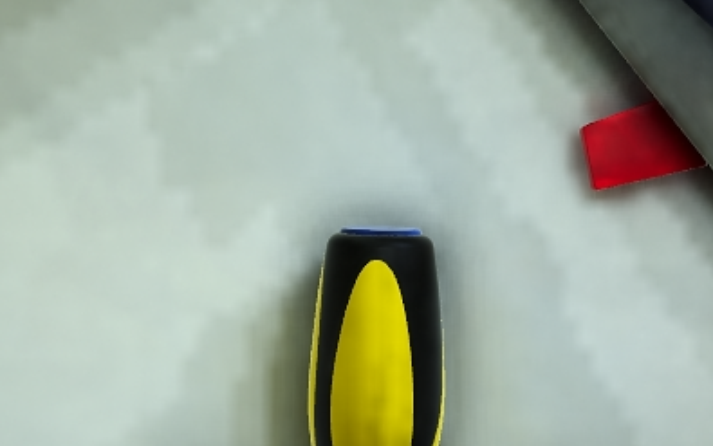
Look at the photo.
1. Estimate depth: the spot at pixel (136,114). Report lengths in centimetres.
21.3 cm
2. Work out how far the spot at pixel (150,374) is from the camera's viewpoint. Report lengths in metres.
0.212 m
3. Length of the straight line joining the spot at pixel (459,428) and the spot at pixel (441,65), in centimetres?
8.4 cm
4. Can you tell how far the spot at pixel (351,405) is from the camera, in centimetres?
18.3 cm
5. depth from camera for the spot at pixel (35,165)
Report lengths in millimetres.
213 mm
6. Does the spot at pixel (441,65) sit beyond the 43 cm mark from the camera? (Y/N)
N
